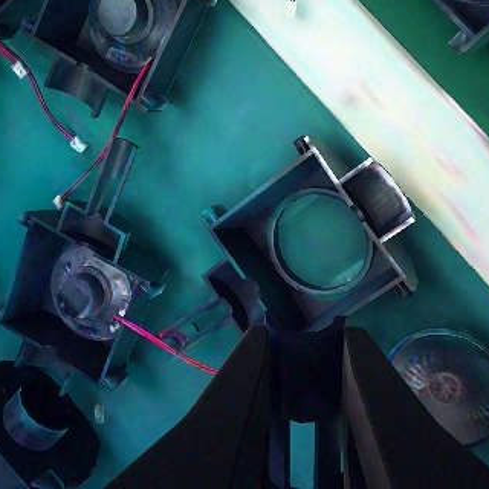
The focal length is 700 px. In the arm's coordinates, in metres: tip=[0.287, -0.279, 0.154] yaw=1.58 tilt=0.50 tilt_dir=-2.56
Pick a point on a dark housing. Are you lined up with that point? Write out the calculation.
Dark housing: pixel (110, 40)
Going straight down, the gripper lands at: (428, 219)
Gap right in the image ≈ -0.135 m
Gap up in the image ≈ 0.075 m
Image right, in the arm's axes = (cos(yaw), sin(yaw)) = (cos(1.58), sin(1.58)) = (-0.009, 1.000)
Image up, in the arm's axes = (-sin(yaw), cos(yaw)) = (-1.000, -0.009)
Move = gap right × image right + gap up × image up = -0.135 × (-0.009, 1.000) + 0.075 × (-1.000, -0.009) = (-0.074, -0.136) m
Goal = tip + move = (0.287, -0.279) + (-0.074, -0.136) = (0.213, -0.415) m
Distance to move = √((-0.074)² + (-0.136)²) = 0.155 m
Lined up (within 0.02 m)? 0.155 ≥ 0.02, so no
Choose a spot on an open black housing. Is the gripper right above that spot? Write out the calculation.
Open black housing: pixel (61, 278)
Going straight down, the gripper lands at: (428, 219)
Gap right in the image ≈ -0.166 m
Gap up in the image ≈ -0.032 m
Image right, in the arm's axes = (cos(yaw), sin(yaw)) = (cos(1.58), sin(1.58)) = (-0.009, 1.000)
Image up, in the arm's axes = (-sin(yaw), cos(yaw)) = (-1.000, -0.009)
Move = gap right × image right + gap up × image up = -0.166 × (-0.009, 1.000) + (-0.032) × (-1.000, -0.009) = (0.033, -0.166) m
Goal = tip + move = (0.287, -0.279) + (0.033, -0.166) = (0.320, -0.445) m
Distance to move = √(0.033² + (-0.166)²) = 0.169 m
Lined up (within 0.02 m)? 0.169 ≥ 0.02, so no
